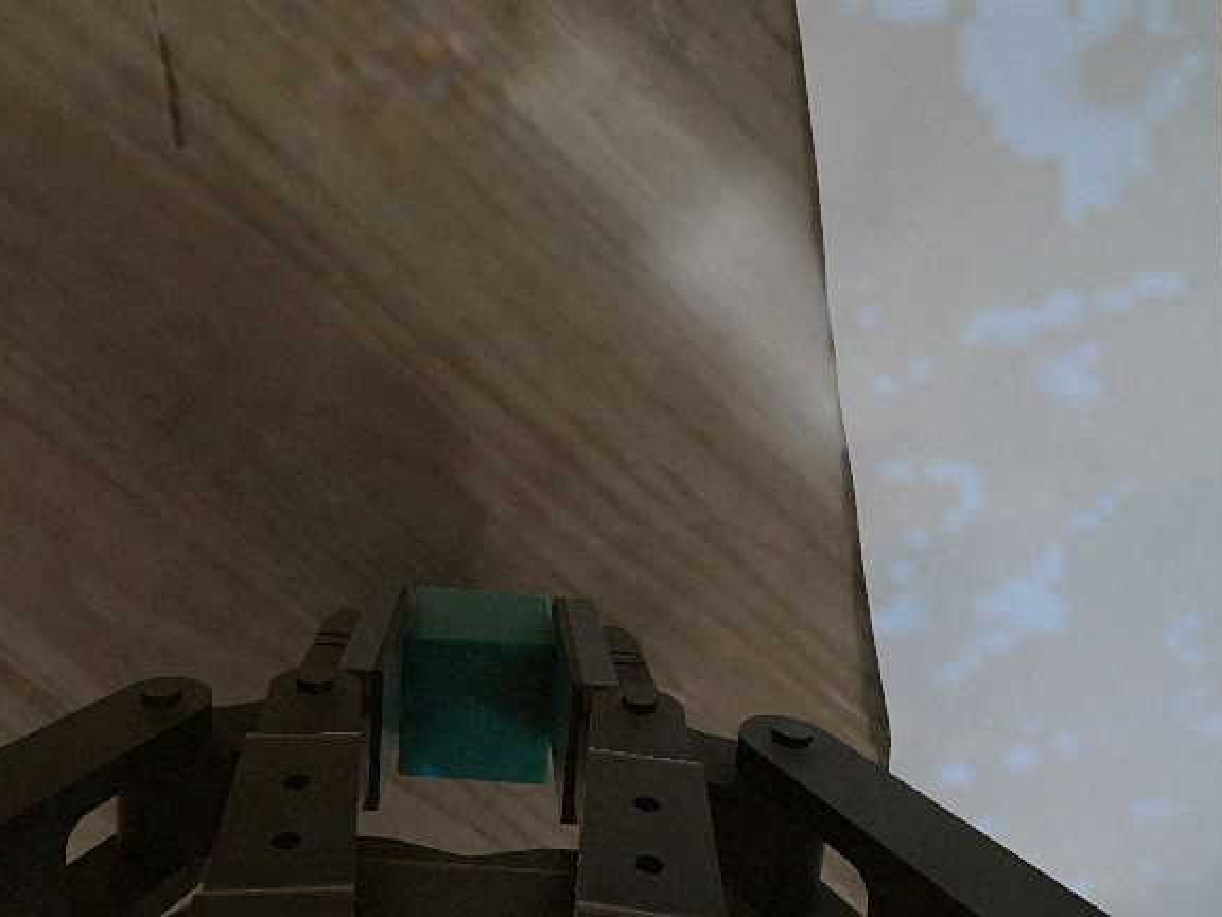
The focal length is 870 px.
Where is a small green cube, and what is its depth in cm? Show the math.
Location: (465, 703)
Edges: (471, 780), (483, 590)
Size in the image = sqrt((483 - 471)^2 + (780 - 590)^2) = 190 px
Real size ≈ 3.5 cm
Distance from the camera = focal length * real size / size in the image = 870 * 3.5 / 190 = 16.0 cm
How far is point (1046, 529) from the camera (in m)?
0.186
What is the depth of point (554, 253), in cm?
17.9
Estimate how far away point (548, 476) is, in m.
0.189
